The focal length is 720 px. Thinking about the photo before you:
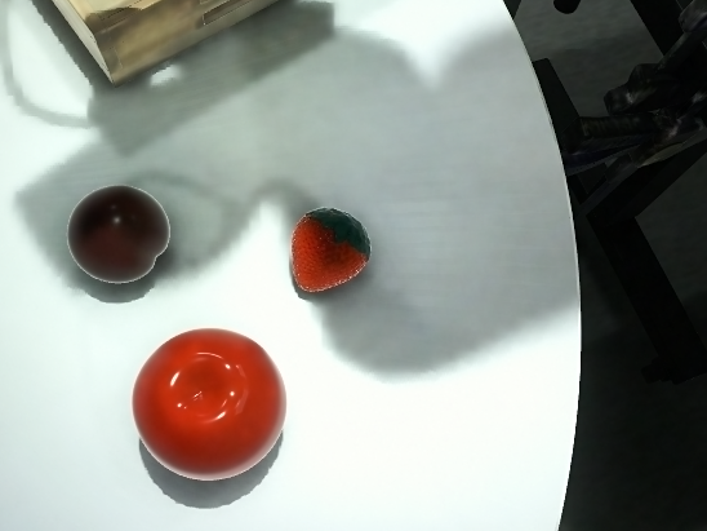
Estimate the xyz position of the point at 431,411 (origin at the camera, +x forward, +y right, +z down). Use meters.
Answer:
(0.399, 0.043, 0.081)

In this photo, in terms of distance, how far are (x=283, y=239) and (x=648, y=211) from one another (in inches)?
40.82

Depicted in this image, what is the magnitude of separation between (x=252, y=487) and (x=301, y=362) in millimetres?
71

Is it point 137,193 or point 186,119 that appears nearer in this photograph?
point 137,193

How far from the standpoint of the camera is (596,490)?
1.12 meters

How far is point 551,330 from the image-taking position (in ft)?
1.38

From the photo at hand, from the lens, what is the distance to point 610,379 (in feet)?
3.87

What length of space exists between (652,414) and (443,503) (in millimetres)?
904

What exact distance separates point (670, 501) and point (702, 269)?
1.328 feet

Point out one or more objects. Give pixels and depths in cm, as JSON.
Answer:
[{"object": "plum", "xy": [138, 222], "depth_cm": 37.8}, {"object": "large red fruit", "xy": [194, 419], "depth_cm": 32.3}, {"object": "red strawberry", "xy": [332, 246], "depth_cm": 38.7}]

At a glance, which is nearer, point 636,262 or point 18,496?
point 18,496

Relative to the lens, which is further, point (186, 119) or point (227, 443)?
point (186, 119)

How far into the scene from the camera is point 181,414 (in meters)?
0.33

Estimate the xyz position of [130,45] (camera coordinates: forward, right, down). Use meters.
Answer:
(0.428, -0.131, -0.130)

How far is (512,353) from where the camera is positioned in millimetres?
414

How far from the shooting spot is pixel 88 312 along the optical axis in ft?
1.33

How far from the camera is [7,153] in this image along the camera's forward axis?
17.05 inches

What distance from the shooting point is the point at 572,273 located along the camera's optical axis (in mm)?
433
